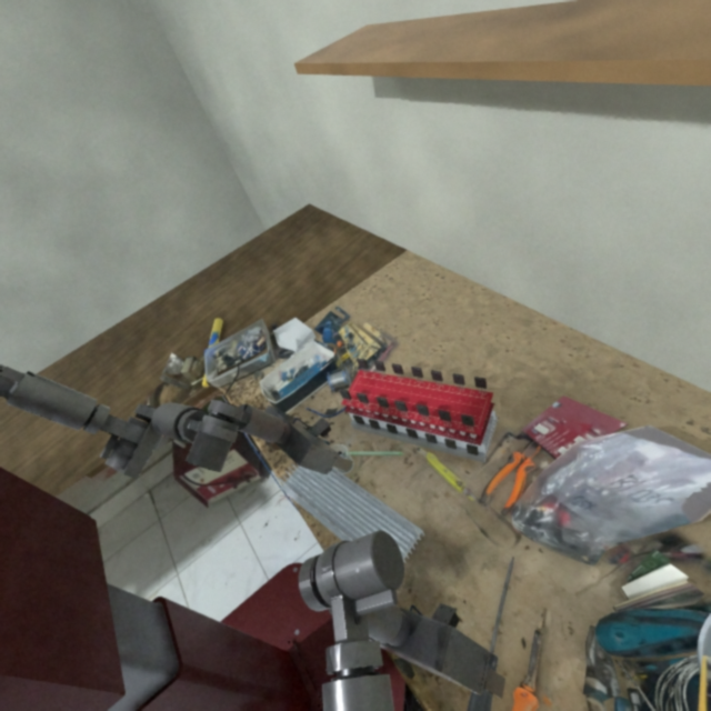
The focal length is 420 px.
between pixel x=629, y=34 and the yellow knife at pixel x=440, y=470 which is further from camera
The yellow knife at pixel x=440, y=470
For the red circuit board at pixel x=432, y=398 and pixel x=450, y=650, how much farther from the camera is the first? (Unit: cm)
About 40.2 centimetres
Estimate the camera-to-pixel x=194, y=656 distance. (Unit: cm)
About 67.0 centimetres
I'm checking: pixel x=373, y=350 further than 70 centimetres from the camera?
Yep
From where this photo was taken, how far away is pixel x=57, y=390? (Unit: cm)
About 69.9 centimetres
